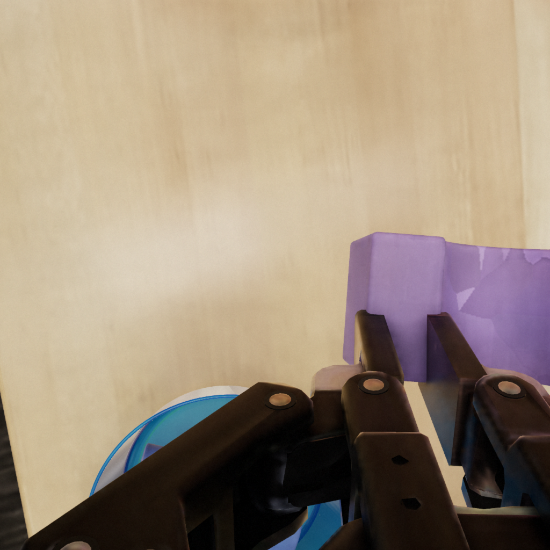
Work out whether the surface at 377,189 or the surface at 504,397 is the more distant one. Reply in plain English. I think the surface at 377,189.
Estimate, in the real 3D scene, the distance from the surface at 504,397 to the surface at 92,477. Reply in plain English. I get 247mm.
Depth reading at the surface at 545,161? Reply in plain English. Roughly 313mm from the viewpoint.
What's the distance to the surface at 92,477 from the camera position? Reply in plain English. Looks like 314mm.
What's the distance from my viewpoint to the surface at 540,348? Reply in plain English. Somewhere near 176mm.
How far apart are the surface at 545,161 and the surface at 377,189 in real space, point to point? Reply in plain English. approx 85mm
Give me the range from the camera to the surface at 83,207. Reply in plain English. Close to 294mm.
